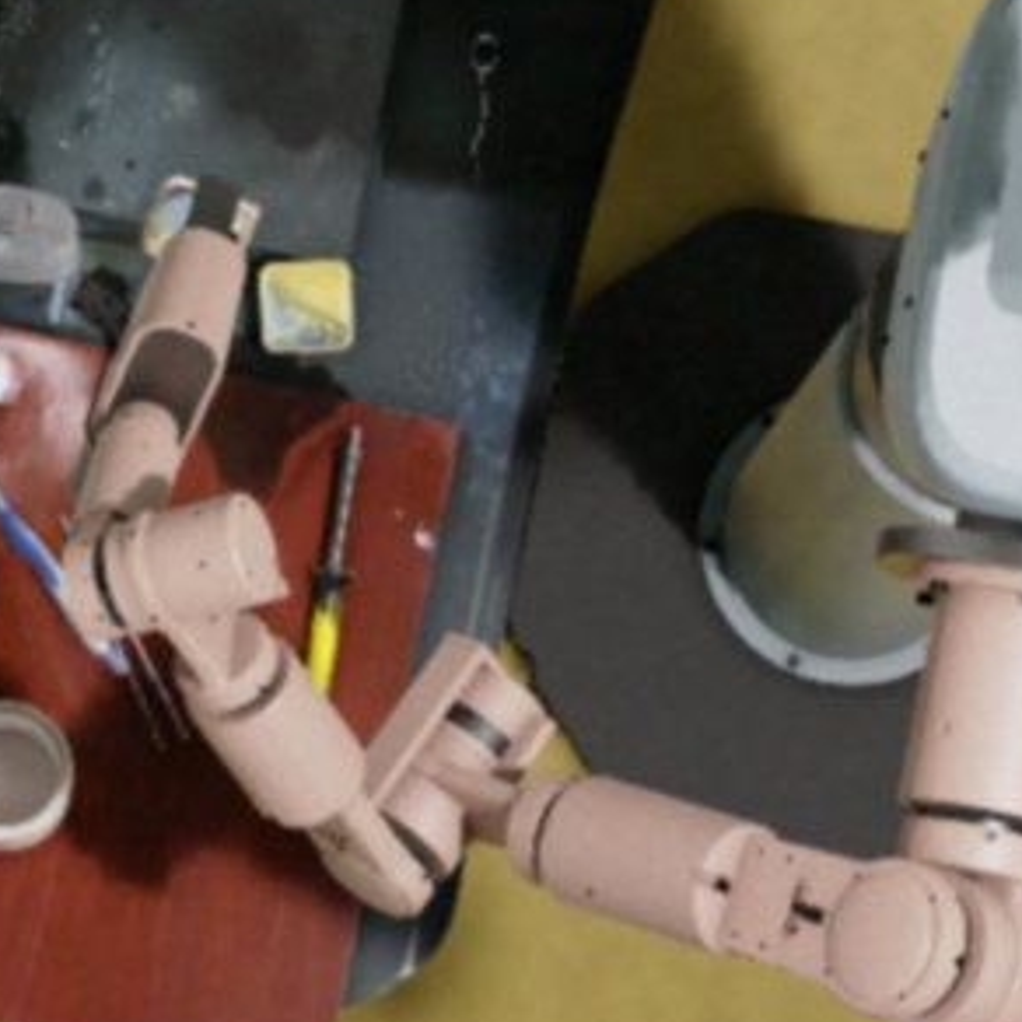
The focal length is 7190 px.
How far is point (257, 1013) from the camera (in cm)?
434.1
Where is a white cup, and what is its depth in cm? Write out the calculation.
Location: (15, 796)
Edge pixels: (3, 700), (3, 849)
Apparent size = 849 − 700 = 149 px
Real size ≈ 9.0 cm
Distance from the camera = focal length × real size / apparent size = 7190 × 9.0 / 149 = 434.3 cm
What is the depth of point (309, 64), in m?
4.454
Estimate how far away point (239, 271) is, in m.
4.007
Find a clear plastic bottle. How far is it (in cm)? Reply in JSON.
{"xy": [33, 250], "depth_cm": 432.1}
